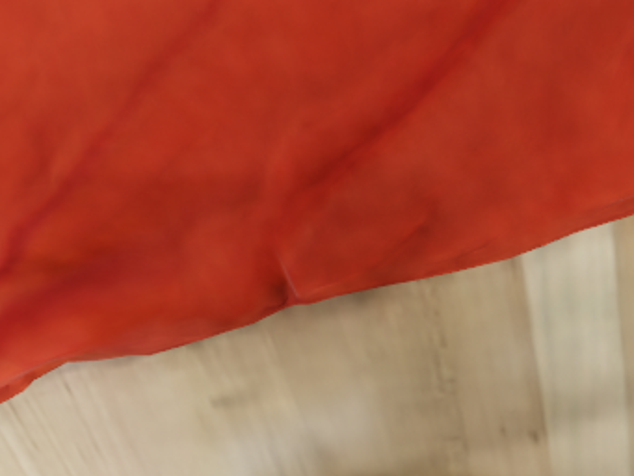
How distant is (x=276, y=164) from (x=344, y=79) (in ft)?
0.090

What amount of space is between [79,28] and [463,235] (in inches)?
4.10

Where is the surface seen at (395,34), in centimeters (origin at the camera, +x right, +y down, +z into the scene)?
(2.1, -4.9, 9.2)

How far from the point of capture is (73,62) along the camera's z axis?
0.359 feet

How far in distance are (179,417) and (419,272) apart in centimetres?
9.3

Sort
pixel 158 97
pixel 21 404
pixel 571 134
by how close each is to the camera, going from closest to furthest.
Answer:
pixel 571 134, pixel 158 97, pixel 21 404

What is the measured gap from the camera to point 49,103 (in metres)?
0.114

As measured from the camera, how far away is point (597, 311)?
10.0 cm

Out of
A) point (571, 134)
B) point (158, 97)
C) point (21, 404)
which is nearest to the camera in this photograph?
point (571, 134)

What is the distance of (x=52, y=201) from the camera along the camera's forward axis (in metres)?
0.116

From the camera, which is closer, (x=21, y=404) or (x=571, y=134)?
(x=571, y=134)

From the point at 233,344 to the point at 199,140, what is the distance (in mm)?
62

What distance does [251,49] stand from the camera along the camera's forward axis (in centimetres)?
9.8

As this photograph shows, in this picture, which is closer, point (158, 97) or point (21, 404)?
point (158, 97)

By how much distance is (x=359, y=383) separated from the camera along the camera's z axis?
0.125 meters

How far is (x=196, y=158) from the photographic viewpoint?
0.114 metres

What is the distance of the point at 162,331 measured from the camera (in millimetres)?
126

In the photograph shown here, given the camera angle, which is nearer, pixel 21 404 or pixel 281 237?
pixel 281 237

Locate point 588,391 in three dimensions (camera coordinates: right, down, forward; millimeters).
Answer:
(87, 49, 108)

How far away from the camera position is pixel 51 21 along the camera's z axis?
4.38 inches

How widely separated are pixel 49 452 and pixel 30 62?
0.124m

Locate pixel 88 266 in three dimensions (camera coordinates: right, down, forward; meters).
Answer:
(-0.057, 0.007, 0.125)

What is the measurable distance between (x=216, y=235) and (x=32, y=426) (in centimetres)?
9.9
